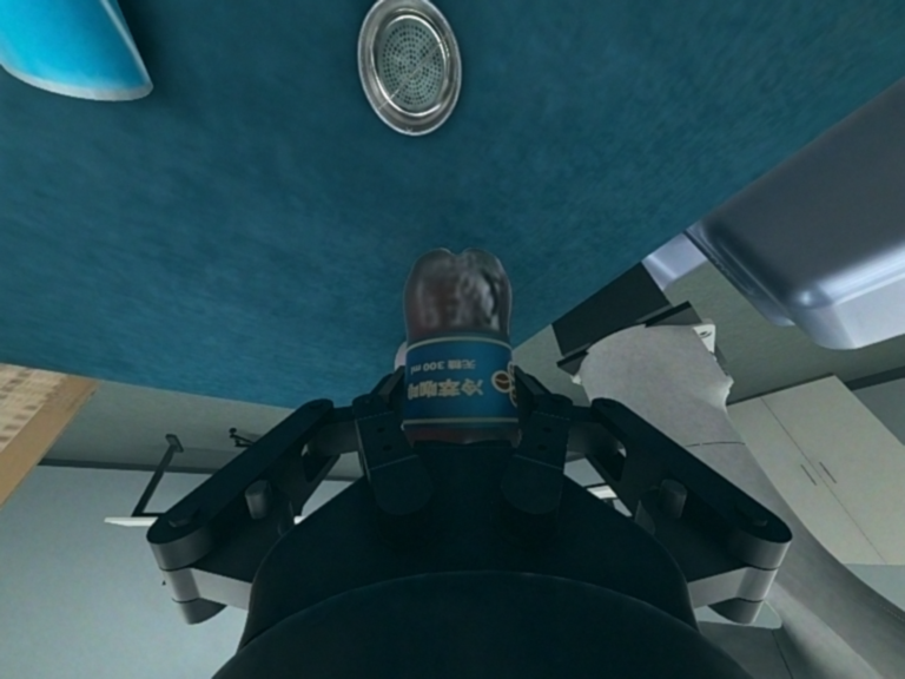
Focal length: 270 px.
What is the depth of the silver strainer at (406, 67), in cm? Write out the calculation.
Physical size ~ 5.1 cm
Opposite edges: (358, 67), (461, 67)
Apparent size = 461 - 358 = 103 px
Distance from the camera = focal length * physical size / apparent size = 270 * 5.1 / 103 = 13.4 cm
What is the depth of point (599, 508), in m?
0.062
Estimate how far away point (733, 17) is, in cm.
13.6
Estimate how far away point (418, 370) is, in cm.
11.8
